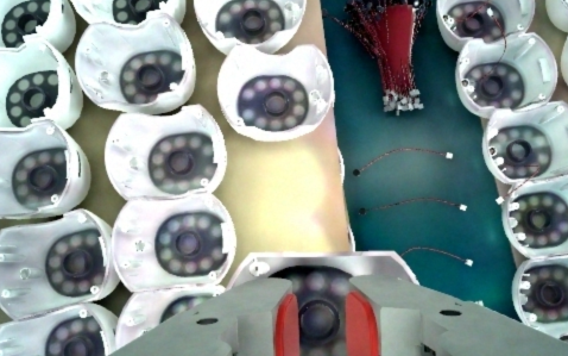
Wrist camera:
Q: Less than 20 in from the camera: is that where the surface at (127,86) is? Return JSON.
A: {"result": true}
Q: Can you estimate how far the surface at (265,166) is from the surface at (536,80) in inches? Return JSON.
A: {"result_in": 9.9}
Q: Can you tell how far the surface at (367,64) is from the camera in inches? Return JSON.
A: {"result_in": 15.8}
